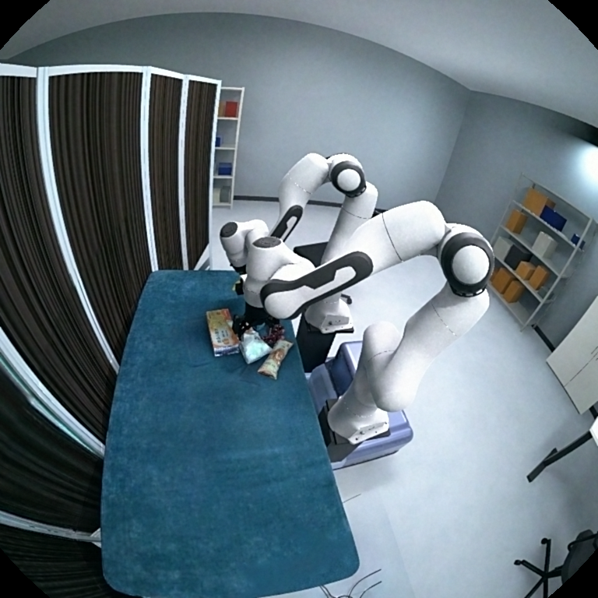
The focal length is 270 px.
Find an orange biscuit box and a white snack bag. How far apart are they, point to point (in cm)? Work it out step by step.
Orange biscuit box: pixel (218, 337), depth ~ 98.2 cm
White snack bag: pixel (251, 343), depth ~ 99.0 cm
Gap in the image plane ~ 13.1 cm
Depth gap = 99.0 - 98.2 = 0.8 cm
Distance = sqrt(gap in the image plane**2 + depth gap**2) = sqrt(13.1**2 + 0.8**2) = 13.1 cm
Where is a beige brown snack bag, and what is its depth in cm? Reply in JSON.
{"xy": [272, 364], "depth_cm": 96.0}
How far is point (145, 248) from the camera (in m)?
1.19
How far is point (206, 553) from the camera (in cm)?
45.2
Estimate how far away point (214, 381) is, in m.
0.89
